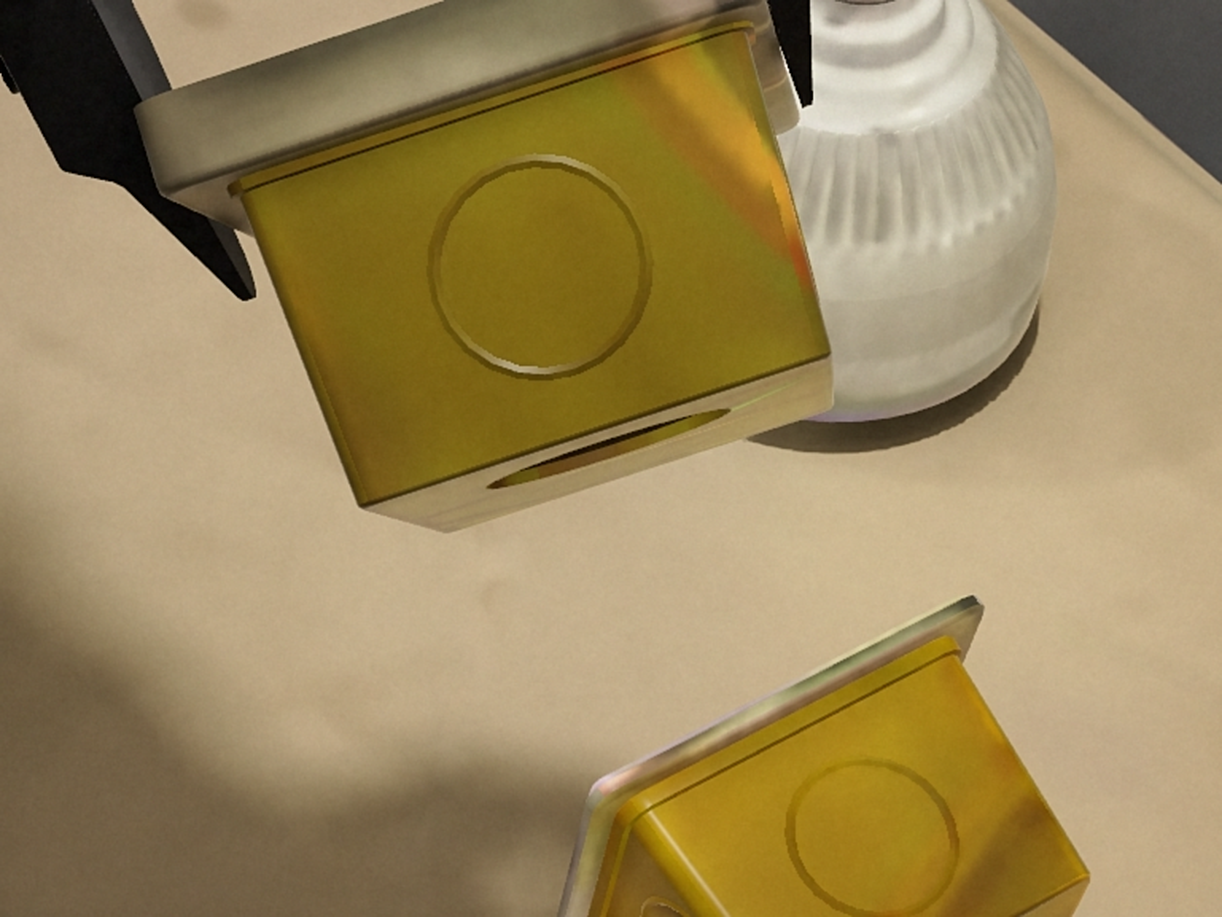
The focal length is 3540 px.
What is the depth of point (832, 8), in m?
0.647
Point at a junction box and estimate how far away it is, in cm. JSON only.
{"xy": [422, 226], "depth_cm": 40.8}
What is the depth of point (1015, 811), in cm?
52.1
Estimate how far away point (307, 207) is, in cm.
40.8
